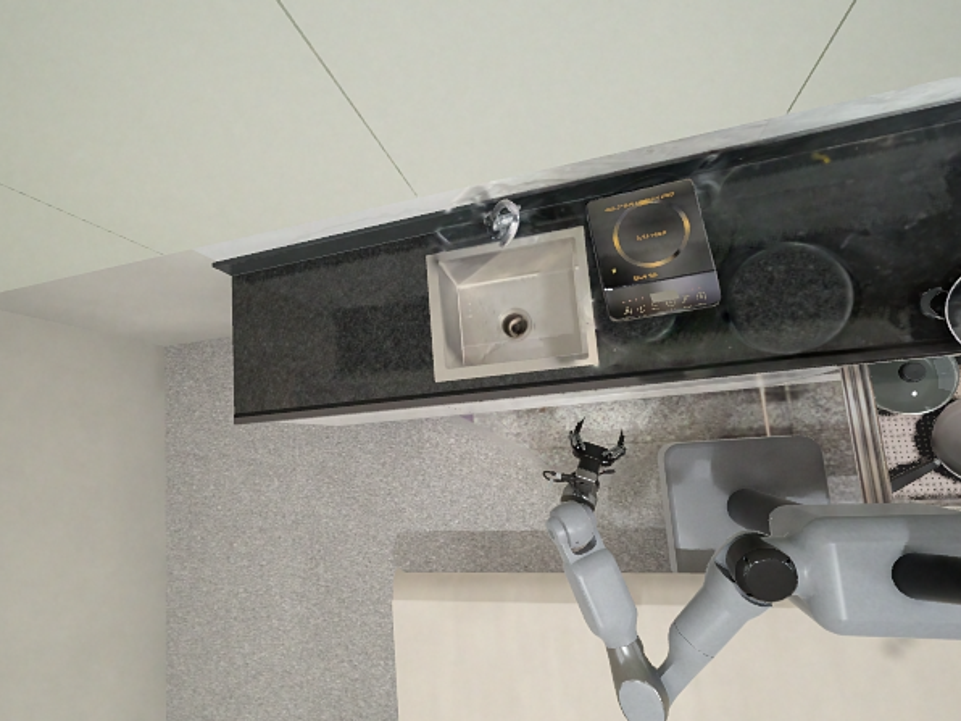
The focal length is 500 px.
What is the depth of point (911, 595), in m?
0.794
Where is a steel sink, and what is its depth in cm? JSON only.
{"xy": [561, 278], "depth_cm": 163.3}
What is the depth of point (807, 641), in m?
1.294
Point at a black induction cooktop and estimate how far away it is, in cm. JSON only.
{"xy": [669, 237], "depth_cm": 126.5}
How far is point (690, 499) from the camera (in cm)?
173.5
